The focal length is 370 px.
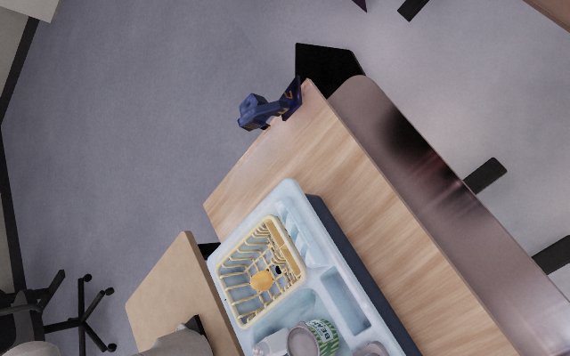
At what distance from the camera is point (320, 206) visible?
63.1 cm

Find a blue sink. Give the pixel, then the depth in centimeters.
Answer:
[318, 239], 56.2 centimeters

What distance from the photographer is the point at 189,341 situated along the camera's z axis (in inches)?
33.11

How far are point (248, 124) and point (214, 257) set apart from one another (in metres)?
0.265

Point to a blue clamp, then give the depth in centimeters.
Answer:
(253,105), 69.2 centimeters

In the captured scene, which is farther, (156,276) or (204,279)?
(156,276)

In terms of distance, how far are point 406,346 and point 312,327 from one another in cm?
13.9

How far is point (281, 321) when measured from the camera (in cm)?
66.4

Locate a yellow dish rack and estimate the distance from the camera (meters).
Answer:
(285,239), 0.593 meters

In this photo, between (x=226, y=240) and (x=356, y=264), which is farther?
(x=226, y=240)

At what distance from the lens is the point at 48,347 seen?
0.654m

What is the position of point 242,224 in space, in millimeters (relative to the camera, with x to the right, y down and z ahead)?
(-76, 84, 669)

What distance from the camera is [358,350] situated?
0.494 m

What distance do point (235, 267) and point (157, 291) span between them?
16.13 inches

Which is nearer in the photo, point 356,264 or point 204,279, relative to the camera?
point 356,264

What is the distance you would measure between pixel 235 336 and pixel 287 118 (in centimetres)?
49.5

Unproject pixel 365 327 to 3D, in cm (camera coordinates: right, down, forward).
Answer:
(11.8, 21.8, 54.2)

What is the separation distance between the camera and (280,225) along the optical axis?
1.987 feet

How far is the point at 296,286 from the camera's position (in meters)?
0.573

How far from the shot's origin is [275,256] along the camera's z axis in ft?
2.055
